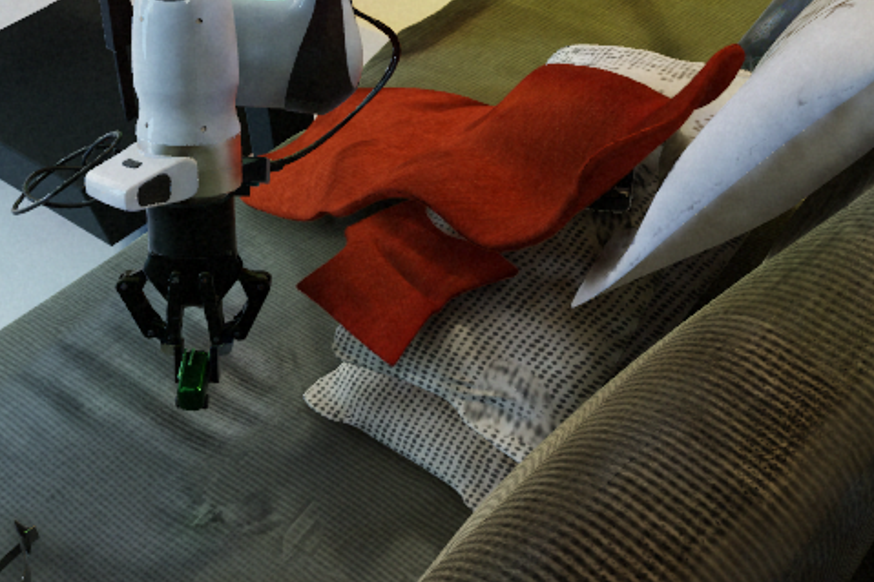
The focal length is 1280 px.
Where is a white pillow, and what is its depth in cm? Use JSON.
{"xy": [842, 53], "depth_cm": 83.1}
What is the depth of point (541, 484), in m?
0.553
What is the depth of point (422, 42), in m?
1.657
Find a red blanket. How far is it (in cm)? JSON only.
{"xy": [402, 258], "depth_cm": 114.1}
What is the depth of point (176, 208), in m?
1.056
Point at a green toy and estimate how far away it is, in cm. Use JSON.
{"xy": [192, 363], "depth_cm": 113.0}
